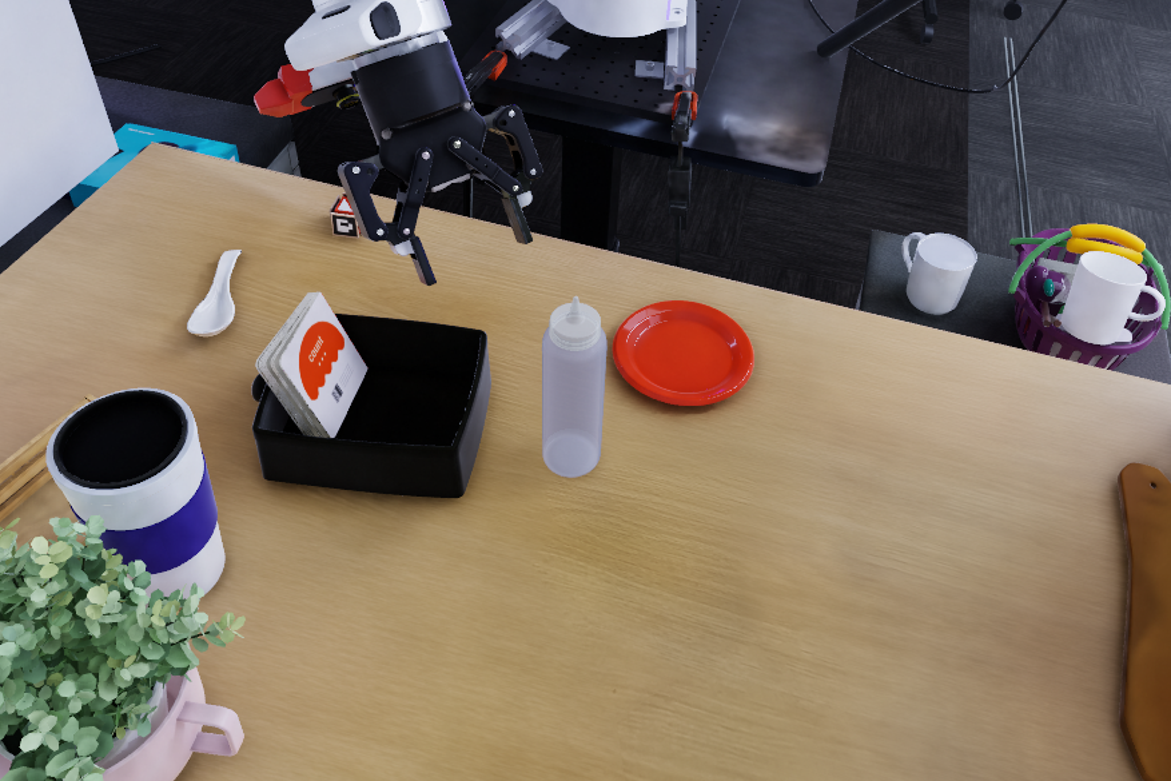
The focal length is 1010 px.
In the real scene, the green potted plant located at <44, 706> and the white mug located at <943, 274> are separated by 959 millimeters, point to point.
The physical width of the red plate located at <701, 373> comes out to 137 millimeters.
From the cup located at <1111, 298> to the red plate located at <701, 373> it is 463 millimeters.
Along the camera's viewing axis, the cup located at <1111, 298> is 1086 millimeters out.
